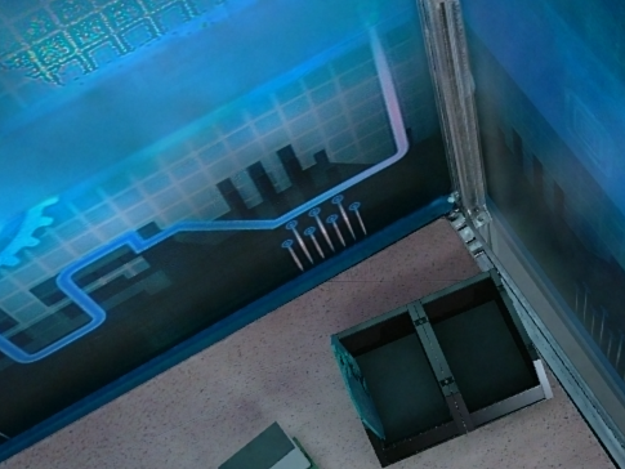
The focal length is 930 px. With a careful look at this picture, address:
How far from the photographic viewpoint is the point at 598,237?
3.291 feet

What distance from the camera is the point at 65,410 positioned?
4.584ft

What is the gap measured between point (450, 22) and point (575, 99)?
0.234m

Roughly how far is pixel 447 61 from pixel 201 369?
586 millimetres

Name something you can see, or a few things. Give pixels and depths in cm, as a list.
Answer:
- teal octagonal panel (371,418): 119.7 cm

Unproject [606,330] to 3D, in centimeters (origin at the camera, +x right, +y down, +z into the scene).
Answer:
(37.4, 12.2, 117.7)

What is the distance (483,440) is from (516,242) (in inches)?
12.53

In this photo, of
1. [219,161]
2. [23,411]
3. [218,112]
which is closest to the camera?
[218,112]

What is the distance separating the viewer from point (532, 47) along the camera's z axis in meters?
0.879

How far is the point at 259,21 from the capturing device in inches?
37.78

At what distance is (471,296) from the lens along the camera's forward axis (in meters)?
1.277

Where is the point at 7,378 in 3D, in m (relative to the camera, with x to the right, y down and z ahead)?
(-0.415, 0.195, 1.269)

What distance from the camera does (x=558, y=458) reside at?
3.928 feet

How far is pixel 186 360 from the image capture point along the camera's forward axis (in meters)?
1.378

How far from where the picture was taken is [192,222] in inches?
46.75

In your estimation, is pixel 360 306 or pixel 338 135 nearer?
pixel 338 135

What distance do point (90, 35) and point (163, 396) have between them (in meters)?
0.642

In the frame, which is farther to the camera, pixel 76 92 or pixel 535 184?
pixel 535 184
